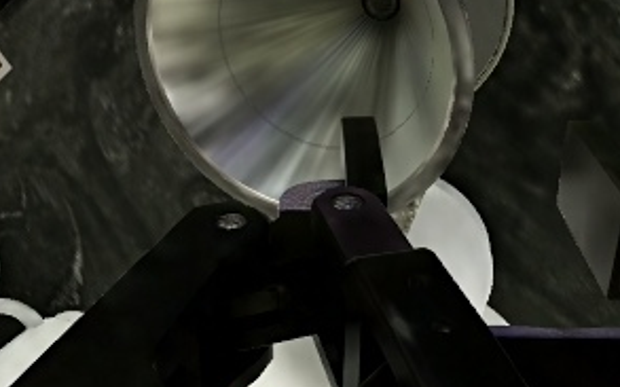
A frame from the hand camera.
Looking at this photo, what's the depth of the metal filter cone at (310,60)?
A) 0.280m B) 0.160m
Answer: A
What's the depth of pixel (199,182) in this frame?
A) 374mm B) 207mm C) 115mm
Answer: A
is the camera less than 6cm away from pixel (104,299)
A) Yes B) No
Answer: B
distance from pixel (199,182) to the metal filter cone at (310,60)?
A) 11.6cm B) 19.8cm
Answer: A
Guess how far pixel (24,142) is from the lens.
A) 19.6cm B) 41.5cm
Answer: B
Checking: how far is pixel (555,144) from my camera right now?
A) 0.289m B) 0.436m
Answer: A
